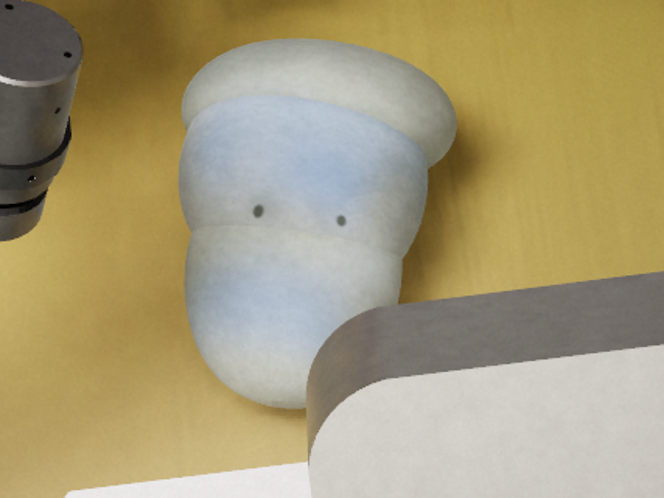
**Question:** From this vantage point, how far off is the light blue plush toy at pixel [305, 182]?
[A] 0.77 meters
[B] 1.39 meters
[C] 2.50 meters
[D] 4.49 meters
**Answer:** B

**Question:** From this vantage point, how far off is the point at [428, 143]?
[A] 1.43 meters
[B] 0.67 meters
**Answer:** A

**Question:** From this vantage point, how far off is the point at [496, 302]?
[A] 1.15 meters
[B] 4.90 meters
[C] 0.56 meters
[D] 2.38 meters
**Answer:** C

**Question:** From this vantage point, how far off is the point at [353, 159]?
[A] 1.39 meters
[B] 2.14 meters
**Answer:** A

**Question:** From this vantage point, how far off is the point at [344, 363]?
[A] 1.16 meters
[B] 0.55 meters
**Answer:** B

**Question:** From this vantage point, how far off is the point at [299, 315]?
[A] 0.92 meters
[B] 1.39 meters
**Answer:** B

**Question:** How far into the scene is the point at [263, 304], counting from the camera?
[A] 6.77 meters
[B] 4.00 meters
[C] 2.36 meters
[D] 1.39 meters
**Answer:** D

